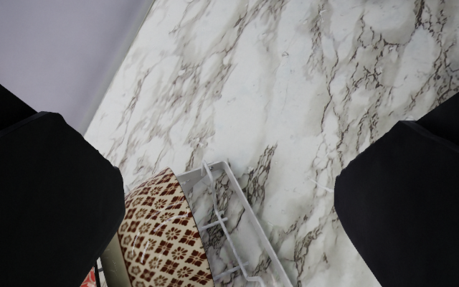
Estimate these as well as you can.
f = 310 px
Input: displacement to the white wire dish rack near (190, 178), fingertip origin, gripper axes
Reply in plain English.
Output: That's 43 mm to the left, 106 mm down and 203 mm forward.
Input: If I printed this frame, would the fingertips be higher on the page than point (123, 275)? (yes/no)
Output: Yes.
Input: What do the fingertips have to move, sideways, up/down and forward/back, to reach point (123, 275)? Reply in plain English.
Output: 67 mm to the left, 103 mm down and 64 mm forward to reach point (123, 275).
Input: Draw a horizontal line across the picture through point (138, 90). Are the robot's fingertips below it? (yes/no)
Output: Yes.
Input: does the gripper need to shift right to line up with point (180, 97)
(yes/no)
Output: no
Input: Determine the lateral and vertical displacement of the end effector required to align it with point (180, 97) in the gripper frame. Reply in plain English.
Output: To center point (180, 97) on the tool axis, the gripper moves 67 mm to the left and 43 mm down.
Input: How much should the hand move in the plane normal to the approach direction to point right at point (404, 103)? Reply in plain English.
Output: The alignment correction needed for point (404, 103) in the gripper frame is 146 mm to the right and 18 mm down.
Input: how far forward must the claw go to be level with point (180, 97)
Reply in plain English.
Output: Looks like 319 mm.
